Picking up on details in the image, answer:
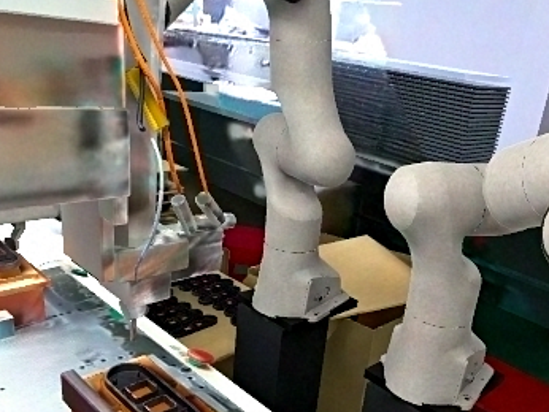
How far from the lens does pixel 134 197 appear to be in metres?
0.519

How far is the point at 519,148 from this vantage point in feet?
2.179

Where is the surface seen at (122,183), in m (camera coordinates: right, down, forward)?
(-0.115, -0.015, 0.453)

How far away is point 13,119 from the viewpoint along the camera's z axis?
39.0cm

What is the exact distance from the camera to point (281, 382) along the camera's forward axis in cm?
113.8

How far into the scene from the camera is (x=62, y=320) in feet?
2.855

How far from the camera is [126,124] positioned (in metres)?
0.442

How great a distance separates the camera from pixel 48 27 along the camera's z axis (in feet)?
1.303

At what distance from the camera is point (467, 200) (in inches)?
30.49

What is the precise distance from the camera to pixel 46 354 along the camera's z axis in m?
0.781

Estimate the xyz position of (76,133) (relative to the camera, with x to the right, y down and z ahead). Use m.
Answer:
(-0.136, -0.048, 0.420)

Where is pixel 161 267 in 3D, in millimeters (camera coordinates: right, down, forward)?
(-107, 61, 552)
